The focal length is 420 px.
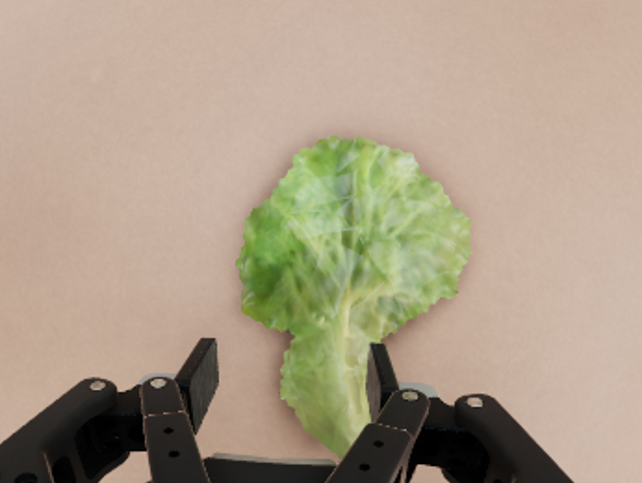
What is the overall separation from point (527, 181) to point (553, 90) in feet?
0.23

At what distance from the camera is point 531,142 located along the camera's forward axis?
23.1 centimetres

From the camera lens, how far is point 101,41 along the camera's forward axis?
0.24m

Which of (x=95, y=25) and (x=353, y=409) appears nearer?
(x=353, y=409)

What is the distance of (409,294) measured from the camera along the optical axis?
21.5 centimetres

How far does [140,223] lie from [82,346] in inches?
3.38

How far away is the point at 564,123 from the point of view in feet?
0.76

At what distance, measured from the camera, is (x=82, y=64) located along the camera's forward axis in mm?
239

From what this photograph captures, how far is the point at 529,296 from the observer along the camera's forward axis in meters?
0.22

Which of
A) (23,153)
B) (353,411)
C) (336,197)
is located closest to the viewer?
(353,411)

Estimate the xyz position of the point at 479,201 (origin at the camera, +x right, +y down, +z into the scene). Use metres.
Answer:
(0.092, -0.023, 0.228)

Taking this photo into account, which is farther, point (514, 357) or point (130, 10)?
point (130, 10)

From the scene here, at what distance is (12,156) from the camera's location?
0.23m

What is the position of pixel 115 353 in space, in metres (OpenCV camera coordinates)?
(-0.123, 0.067, 0.223)

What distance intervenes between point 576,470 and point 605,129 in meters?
0.23

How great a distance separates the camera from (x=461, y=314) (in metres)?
0.22

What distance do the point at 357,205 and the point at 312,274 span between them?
4.2 centimetres
